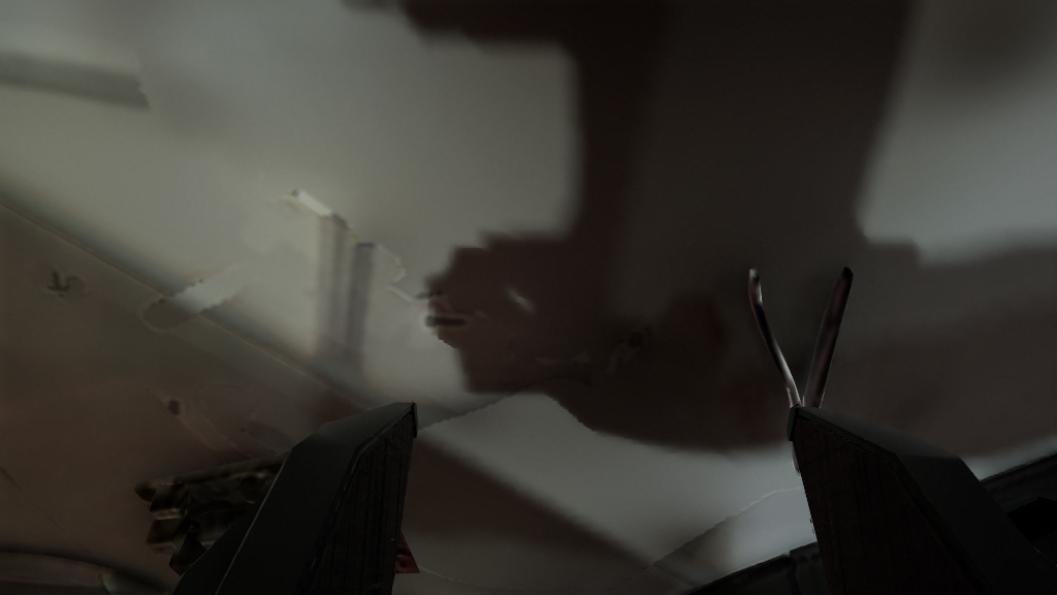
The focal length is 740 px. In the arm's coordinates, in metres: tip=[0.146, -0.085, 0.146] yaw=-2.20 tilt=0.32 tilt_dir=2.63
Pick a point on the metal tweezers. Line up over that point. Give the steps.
Metal tweezers: at (842, 294)
Spot straight below the gripper: (590, 201)
Gap right in the picture ~ 0.053 m
Gap up in the picture ~ -0.020 m
Picture right, in the arm's axes = (cos(yaw), sin(yaw)) = (cos(-2.20), sin(-2.20)) = (-0.589, -0.808)
Picture up, in the arm's axes = (-sin(yaw), cos(yaw)) = (0.808, -0.589)
Move = gap right * picture right + gap up * picture up = 0.053 * (-0.589, -0.808) + (-0.020) * (0.808, -0.589) = (-0.047, -0.031) m
Target = tip + move = (0.146, -0.085) + (-0.047, -0.031) = (0.099, -0.116) m
Distance to move = sqrt((-0.047)**2 + (-0.031)**2) = 0.056 m
Lined up to begin with (within 0.02 m)? 0.056 >= 0.02, so no
